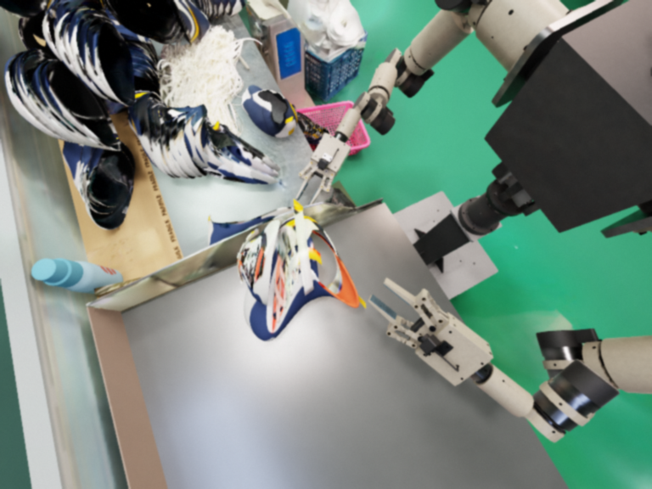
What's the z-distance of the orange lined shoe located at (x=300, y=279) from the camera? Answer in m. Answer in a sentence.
The orange lined shoe located at (x=300, y=279) has a depth from the camera of 0.666 meters.
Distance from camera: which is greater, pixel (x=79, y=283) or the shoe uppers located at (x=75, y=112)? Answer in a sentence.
Of pixel (x=79, y=283) and the shoe uppers located at (x=75, y=112), the one sitting further away is the shoe uppers located at (x=75, y=112).
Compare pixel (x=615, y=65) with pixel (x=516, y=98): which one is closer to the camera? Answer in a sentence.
Depth-wise, of pixel (x=615, y=65) and pixel (x=516, y=98), the nearer is pixel (x=615, y=65).
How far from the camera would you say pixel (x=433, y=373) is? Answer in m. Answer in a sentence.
Pixel (x=433, y=373) appears at a camera distance of 0.715 meters.
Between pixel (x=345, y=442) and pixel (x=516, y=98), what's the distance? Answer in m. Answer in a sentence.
The distance from pixel (x=345, y=442) to pixel (x=516, y=98) is 0.850 meters.
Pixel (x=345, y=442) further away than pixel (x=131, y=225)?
No.
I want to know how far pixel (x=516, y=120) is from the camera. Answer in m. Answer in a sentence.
From where the picture was taken, pixel (x=516, y=120) is about 0.570 meters away.
